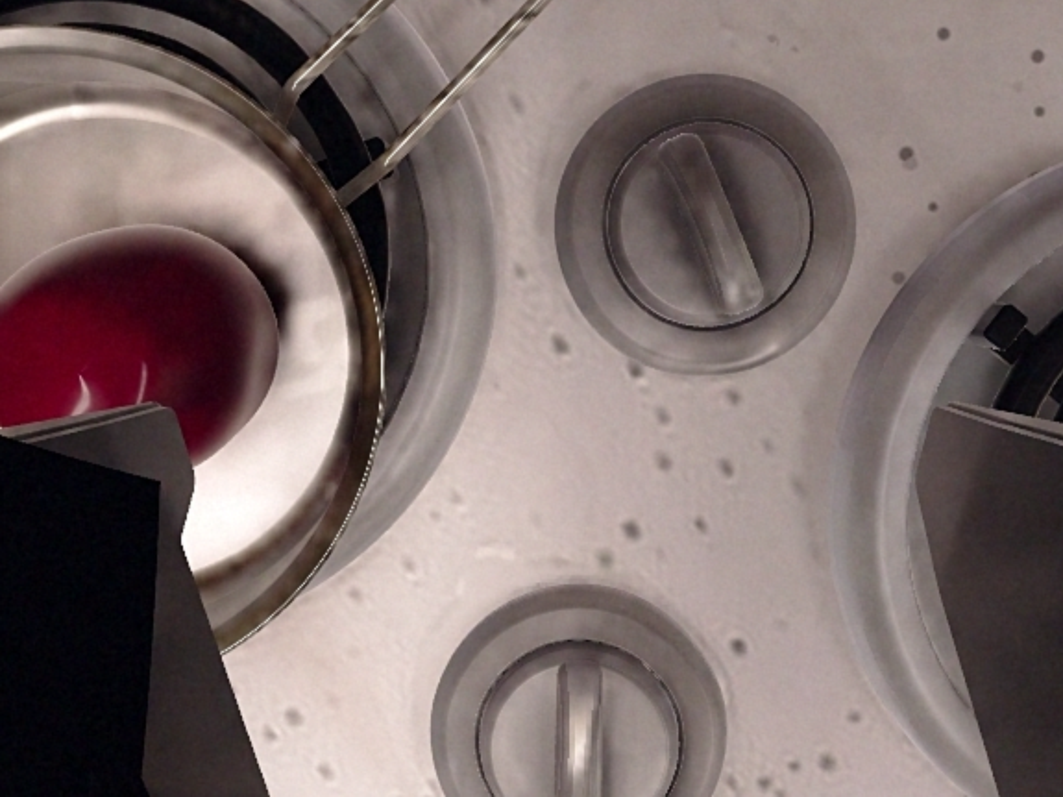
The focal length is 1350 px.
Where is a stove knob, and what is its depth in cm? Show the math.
Pixel: (745, 208)
Opposite edges: (662, 133), (753, 314)
Size in the image = √((753 - 662)² + (314 - 133)²) = 203 px
Physical size ≈ 3.5 cm
Depth = focal length · physical size / size in the image = 1350 · 3.5 / 203 = 23.3 cm
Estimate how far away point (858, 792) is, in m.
0.250
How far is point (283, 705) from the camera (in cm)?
24.7
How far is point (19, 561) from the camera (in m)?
0.018
